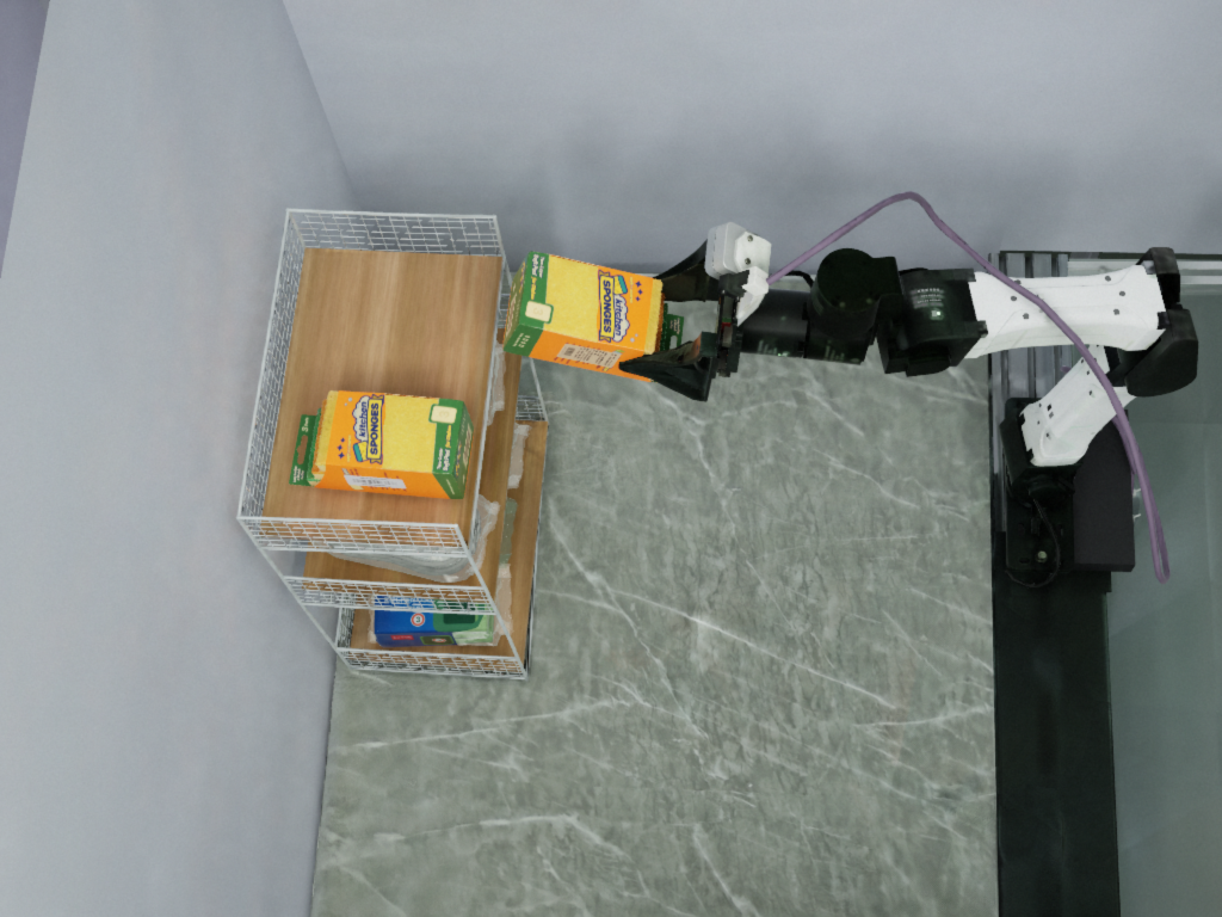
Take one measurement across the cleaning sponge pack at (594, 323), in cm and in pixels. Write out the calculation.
Physical size ≈ 9.3 cm
Edge pixels: (585, 368), (606, 267)
Apparent size = sqrt((606 - 585)^2 + (368 - 267)^2) = 103 px
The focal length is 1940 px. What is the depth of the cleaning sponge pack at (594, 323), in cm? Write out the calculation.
Depth = focal length * physical size / apparent size = 1940 * 9.3 / 103 = 175.2 cm
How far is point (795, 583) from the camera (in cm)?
211.2
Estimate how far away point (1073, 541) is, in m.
2.079
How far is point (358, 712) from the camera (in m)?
2.089
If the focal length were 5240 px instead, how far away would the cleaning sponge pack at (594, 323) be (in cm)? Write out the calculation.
Depth = focal length * physical size / apparent size = 5240 * 9.3 / 103 = 473.1 cm
